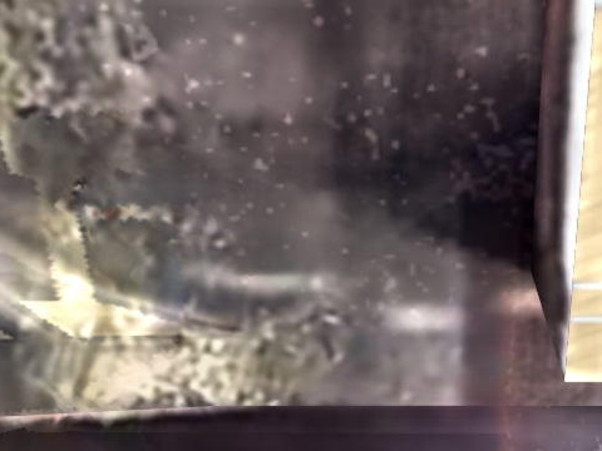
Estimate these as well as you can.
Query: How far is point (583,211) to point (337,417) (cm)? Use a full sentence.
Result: The actual distance between point (583,211) and point (337,417) is close to 11.3 centimetres.
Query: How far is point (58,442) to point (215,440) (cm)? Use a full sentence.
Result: The actual distance between point (58,442) and point (215,440) is close to 4.5 centimetres.
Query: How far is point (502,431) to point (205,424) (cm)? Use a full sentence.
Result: The actual distance between point (502,431) and point (205,424) is close to 8.3 centimetres.
